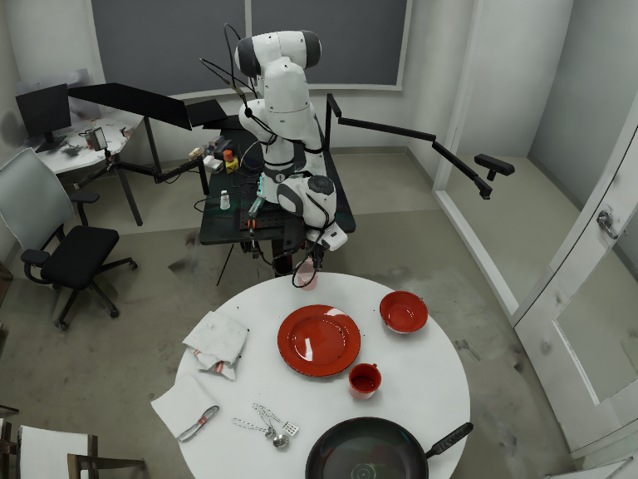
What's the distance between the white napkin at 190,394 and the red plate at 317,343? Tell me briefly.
About 42.1 centimetres, straight-line.
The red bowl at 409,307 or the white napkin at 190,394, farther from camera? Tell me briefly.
The farther one is the red bowl.
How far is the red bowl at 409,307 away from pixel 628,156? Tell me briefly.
The distance is about 118.4 centimetres.
